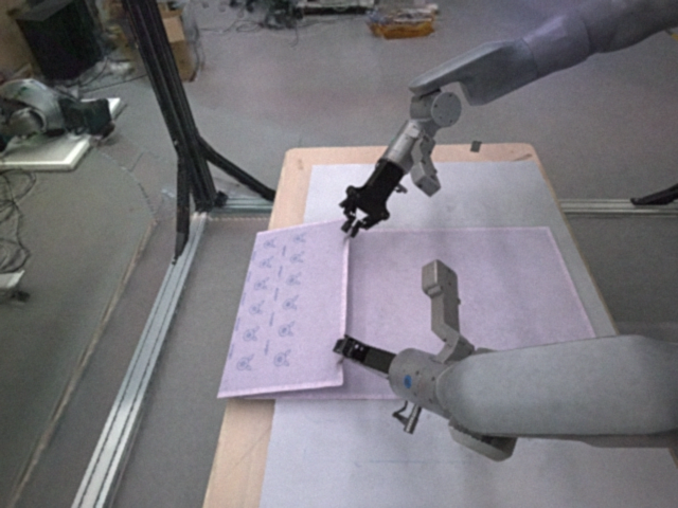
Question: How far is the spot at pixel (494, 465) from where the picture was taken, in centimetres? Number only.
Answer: 57

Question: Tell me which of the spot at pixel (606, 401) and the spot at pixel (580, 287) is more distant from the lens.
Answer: spot at pixel (580, 287)

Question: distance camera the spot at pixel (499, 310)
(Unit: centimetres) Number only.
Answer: 73

